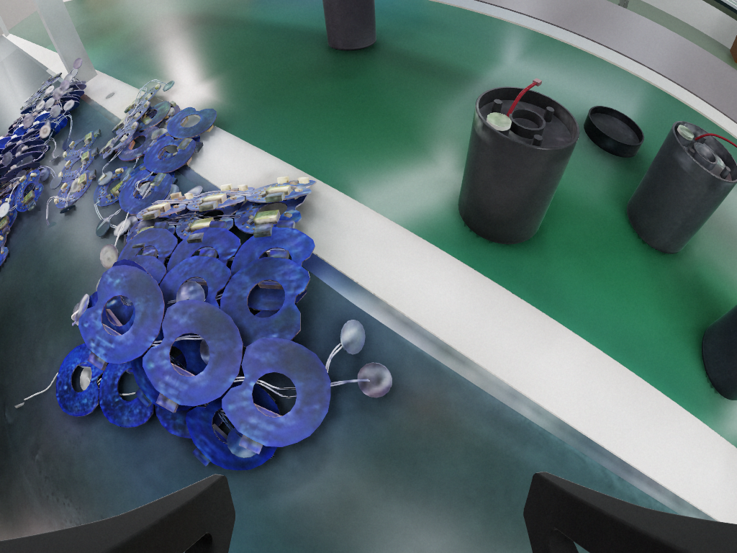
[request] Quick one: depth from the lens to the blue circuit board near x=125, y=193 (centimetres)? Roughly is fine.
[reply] 26 cm
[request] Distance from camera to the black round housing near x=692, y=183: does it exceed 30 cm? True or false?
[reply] false
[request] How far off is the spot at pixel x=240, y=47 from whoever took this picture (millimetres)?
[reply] 418 mm
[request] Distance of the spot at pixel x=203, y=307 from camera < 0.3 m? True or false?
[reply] true
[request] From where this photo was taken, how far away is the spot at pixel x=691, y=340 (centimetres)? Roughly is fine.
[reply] 18 cm
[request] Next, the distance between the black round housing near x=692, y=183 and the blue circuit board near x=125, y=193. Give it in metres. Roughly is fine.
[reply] 0.41 m
